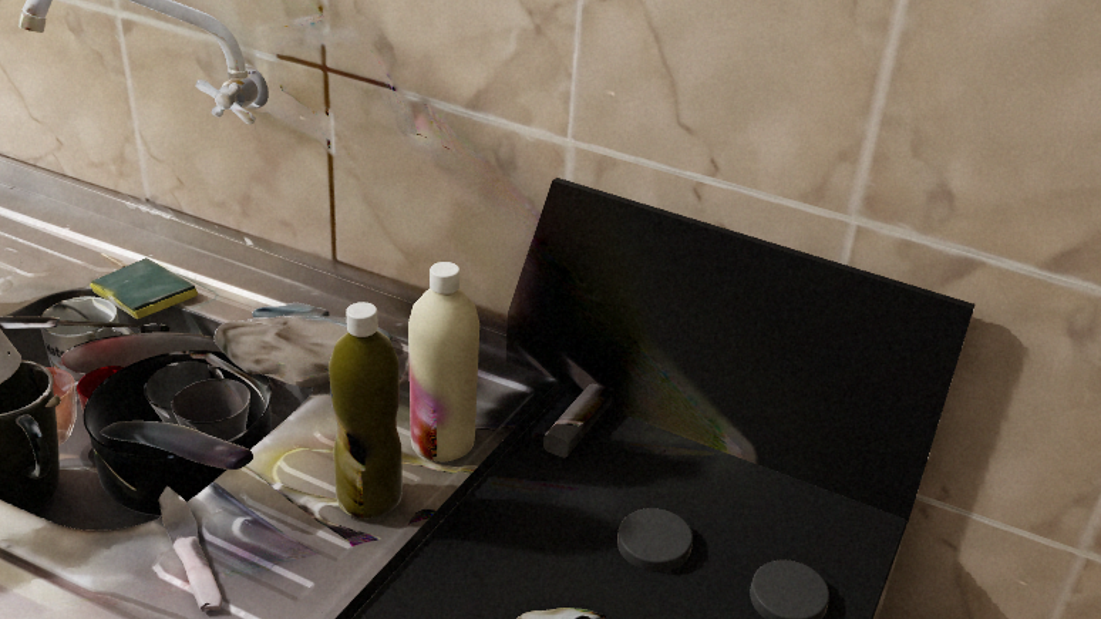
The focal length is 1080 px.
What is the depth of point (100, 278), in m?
1.497
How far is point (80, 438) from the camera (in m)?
1.393
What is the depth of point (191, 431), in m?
1.207
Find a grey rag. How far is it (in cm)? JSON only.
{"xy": [253, 346], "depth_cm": 135.1}
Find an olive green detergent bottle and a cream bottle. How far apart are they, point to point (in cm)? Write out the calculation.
Olive green detergent bottle: pixel (360, 451), depth: about 113.8 cm
Cream bottle: pixel (438, 380), depth: about 121.1 cm
Difference across the image: about 9.6 cm
Depth difference = 121.1 - 113.8 = 7.3 cm
Total distance = sqrt(difference across the image^2 + depth difference^2) = sqrt(9.6^2 + 7.3^2) = 12.1 cm
